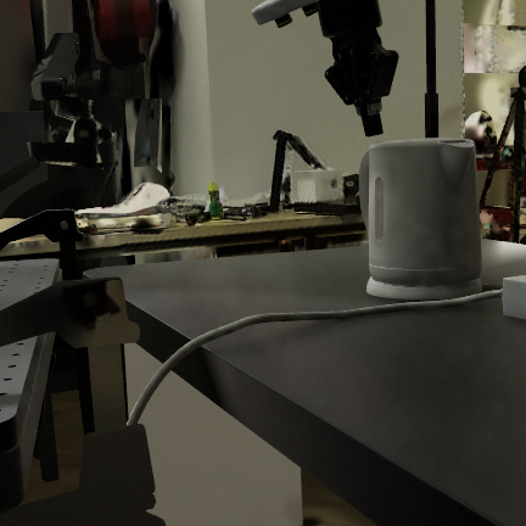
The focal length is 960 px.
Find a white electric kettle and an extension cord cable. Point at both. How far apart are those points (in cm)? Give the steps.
White electric kettle: pixel (424, 233), depth ≈ 106.8 cm
Extension cord cable: pixel (370, 309), depth ≈ 99.4 cm
Offset in the image plane ≈ 10.2 cm
Depth offset = 106.8 - 99.4 = 7.4 cm
Straight-line distance = sqrt(offset in the image plane^2 + depth offset^2) = sqrt(10.2^2 + 7.4^2) = 12.6 cm
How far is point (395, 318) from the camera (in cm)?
97.8
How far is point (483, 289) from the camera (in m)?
1.146
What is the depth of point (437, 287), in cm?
107.8
